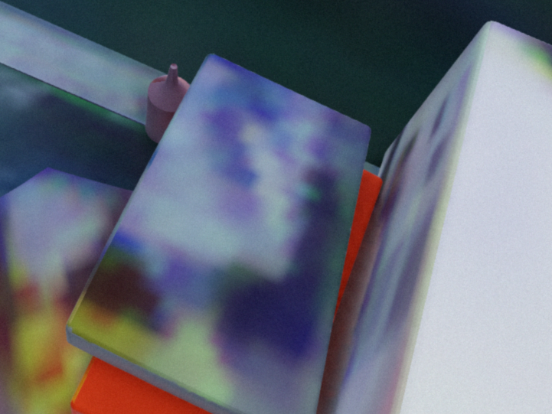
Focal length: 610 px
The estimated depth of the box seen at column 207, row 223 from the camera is 31 cm.
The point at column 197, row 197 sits 31 cm from the camera.
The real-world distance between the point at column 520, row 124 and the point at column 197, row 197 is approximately 17 cm.
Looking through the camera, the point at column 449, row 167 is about 28 cm away.
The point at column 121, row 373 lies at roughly 30 cm from the camera.
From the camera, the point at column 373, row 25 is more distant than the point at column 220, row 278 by 22 cm.
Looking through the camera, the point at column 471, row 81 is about 30 cm away.
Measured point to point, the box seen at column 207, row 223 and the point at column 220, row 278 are 3 cm apart.
